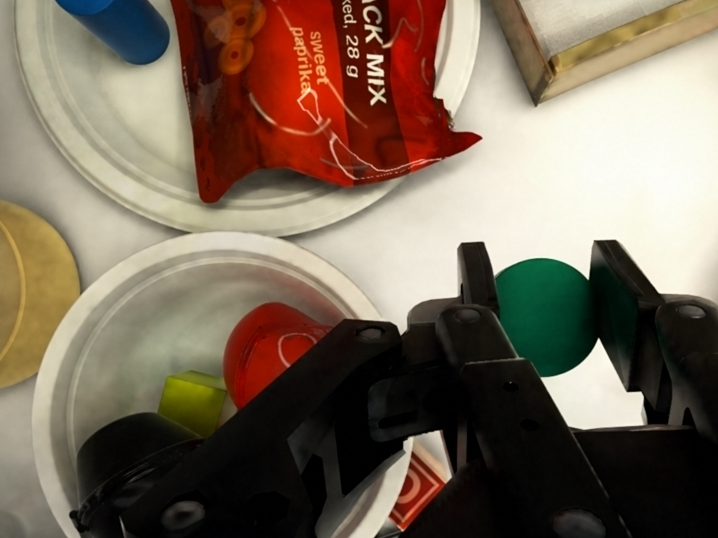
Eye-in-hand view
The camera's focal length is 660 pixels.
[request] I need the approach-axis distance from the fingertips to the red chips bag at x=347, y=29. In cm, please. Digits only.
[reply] 15.6
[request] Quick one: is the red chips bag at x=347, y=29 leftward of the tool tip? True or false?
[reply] true
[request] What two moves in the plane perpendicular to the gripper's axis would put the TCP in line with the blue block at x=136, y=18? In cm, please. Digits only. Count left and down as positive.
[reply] [+15.7, -5.1]
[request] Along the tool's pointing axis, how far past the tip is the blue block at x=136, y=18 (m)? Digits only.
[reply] 0.163
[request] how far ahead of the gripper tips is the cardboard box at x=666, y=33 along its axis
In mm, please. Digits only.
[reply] 165
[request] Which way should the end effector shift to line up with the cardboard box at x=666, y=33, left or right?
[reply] right
